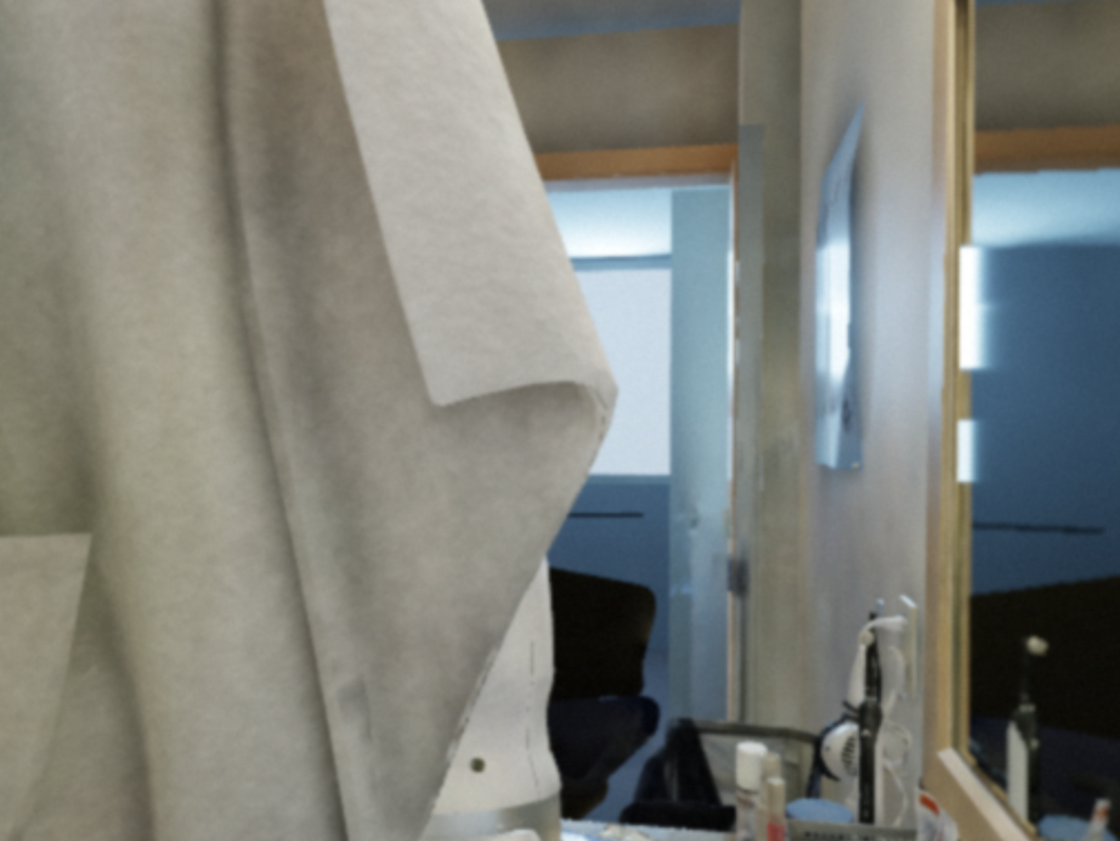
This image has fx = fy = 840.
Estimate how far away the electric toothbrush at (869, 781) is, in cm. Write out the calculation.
Physical size ≈ 12.8 cm
Opposite edges: (869, 703), (869, 824)
Size in pixels = 824 − 703 = 121 px
Distance = focal length × physical size ÷ size in pixels = 840 × 12.8 ÷ 121 = 88.9 cm
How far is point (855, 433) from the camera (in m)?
1.37
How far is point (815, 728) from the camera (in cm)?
185.5
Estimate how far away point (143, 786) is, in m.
0.20
